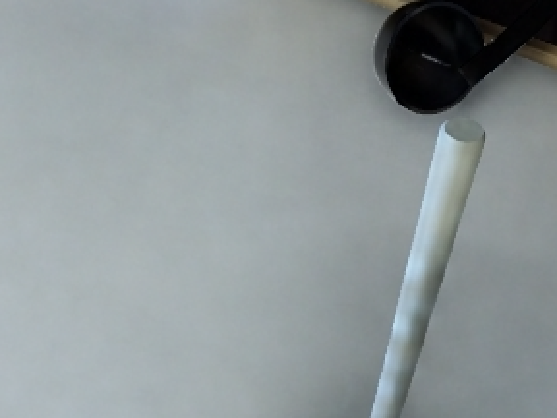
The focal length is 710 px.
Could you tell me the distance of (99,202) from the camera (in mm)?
289

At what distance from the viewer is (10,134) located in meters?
0.30

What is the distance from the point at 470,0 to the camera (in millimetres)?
286

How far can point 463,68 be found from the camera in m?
0.26

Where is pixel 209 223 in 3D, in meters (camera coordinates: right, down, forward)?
(-0.027, 0.006, 0.283)

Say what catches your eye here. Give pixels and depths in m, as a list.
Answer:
- white stick [439, 196]: 0.083 m
- black scoop [441, 64]: 0.286 m

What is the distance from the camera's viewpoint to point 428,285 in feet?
0.31

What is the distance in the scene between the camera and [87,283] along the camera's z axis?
28.1 cm

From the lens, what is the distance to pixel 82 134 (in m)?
0.30

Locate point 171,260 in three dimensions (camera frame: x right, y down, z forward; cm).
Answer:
(-4.2, 2.1, 28.1)

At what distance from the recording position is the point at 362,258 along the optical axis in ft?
0.90
